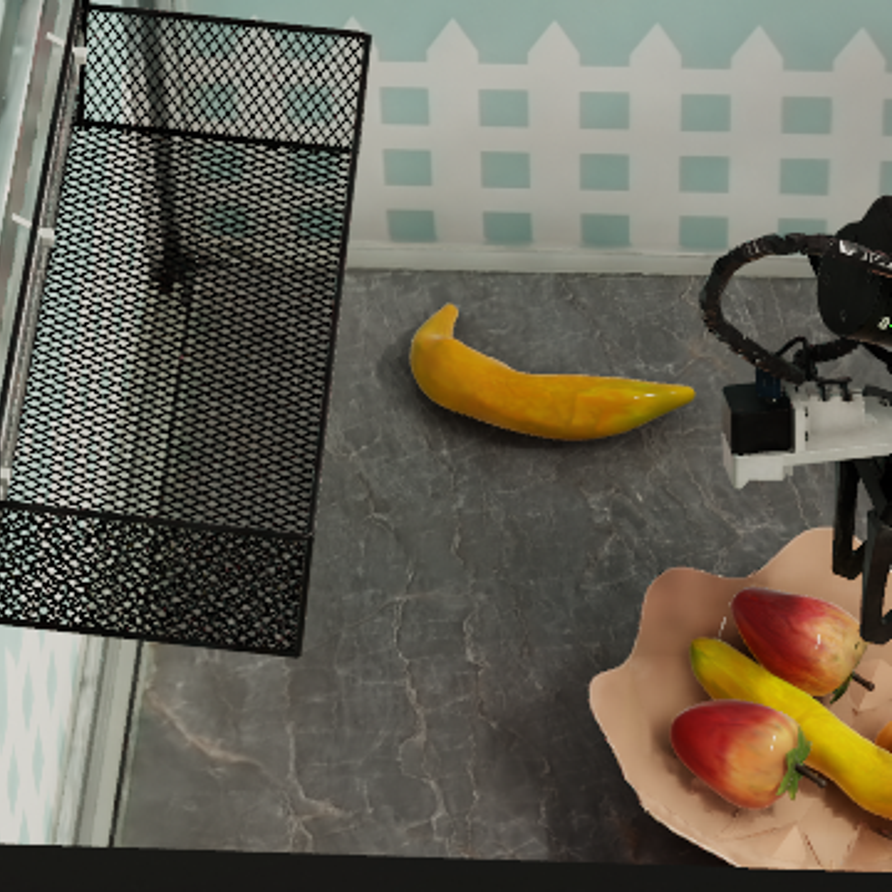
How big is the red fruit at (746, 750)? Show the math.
Physical span ~ 6.4 cm
Edges: (691, 770), (802, 731)
Apparent span = sqrt((802 - 691)**2 + (770 - 731)**2) = 118 px
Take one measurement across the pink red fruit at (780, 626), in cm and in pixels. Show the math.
Physical span ~ 7.5 cm
Edges: (733, 599), (854, 668)
Apparent span = sqrt((854 - 733)**2 + (668 - 599)**2) = 139 px
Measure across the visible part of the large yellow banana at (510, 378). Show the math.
Physical span ~ 14.7 cm
Edges: (411, 344), (642, 423)
Apparent span = sqrt((642 - 411)**2 + (423 - 344)**2) = 244 px
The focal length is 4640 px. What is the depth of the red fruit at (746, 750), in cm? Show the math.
Depth = focal length * physical span / apparent span = 4640 * 6.4 / 118 = 251.7 cm
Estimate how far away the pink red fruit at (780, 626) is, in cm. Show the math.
Depth = focal length * physical span / apparent span = 4640 * 7.5 / 139 = 250.4 cm
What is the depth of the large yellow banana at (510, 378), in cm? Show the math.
Depth = focal length * physical span / apparent span = 4640 * 14.7 / 244 = 279.5 cm
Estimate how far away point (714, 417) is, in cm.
273.8
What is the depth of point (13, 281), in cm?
221.9
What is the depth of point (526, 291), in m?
2.831
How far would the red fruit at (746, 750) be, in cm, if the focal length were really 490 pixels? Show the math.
Depth = focal length * physical span / apparent span = 490 * 6.4 / 118 = 26.6 cm
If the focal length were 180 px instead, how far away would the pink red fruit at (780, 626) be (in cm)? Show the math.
Depth = focal length * physical span / apparent span = 180 * 7.5 / 139 = 9.7 cm
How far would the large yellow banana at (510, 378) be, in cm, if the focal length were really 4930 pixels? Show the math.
Depth = focal length * physical span / apparent span = 4930 * 14.7 / 244 = 297.0 cm
